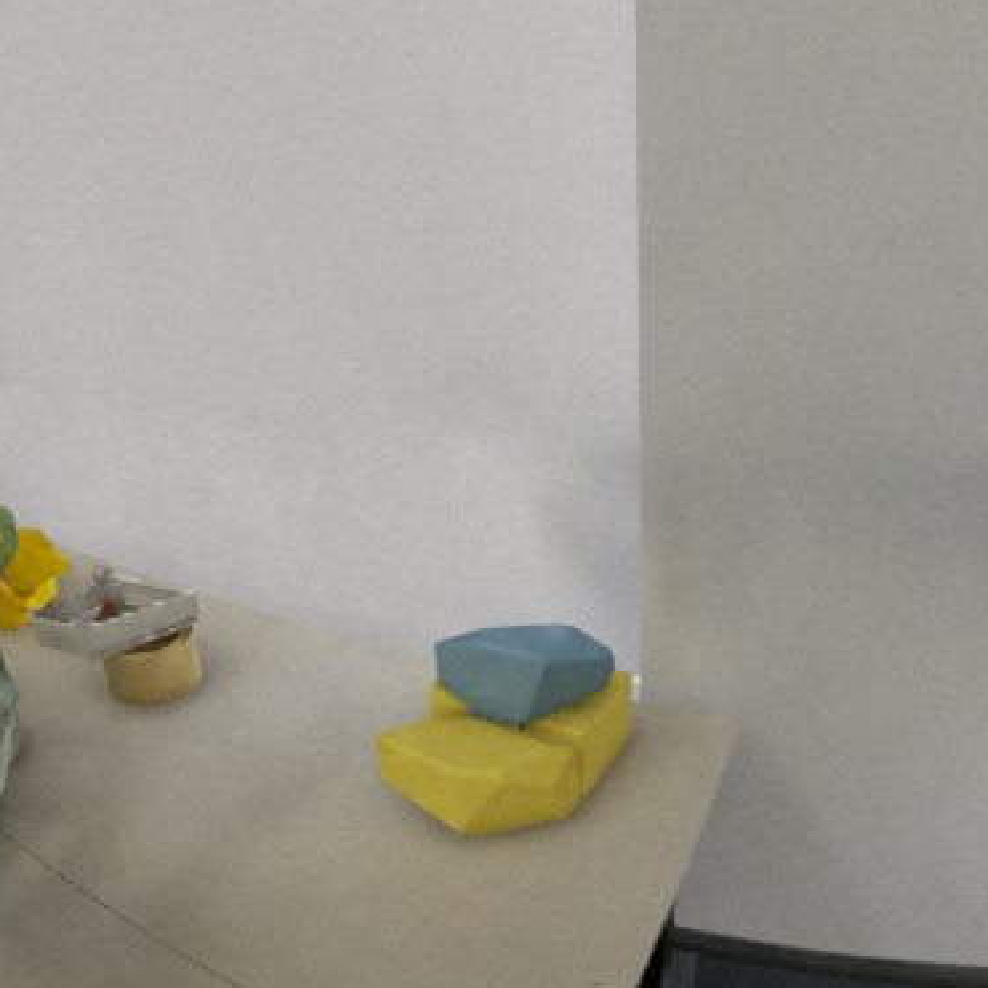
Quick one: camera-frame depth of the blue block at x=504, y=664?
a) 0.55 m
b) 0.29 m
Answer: a
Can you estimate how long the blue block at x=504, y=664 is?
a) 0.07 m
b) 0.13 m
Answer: b
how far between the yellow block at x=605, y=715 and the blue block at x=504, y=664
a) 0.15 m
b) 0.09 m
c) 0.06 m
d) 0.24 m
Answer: b
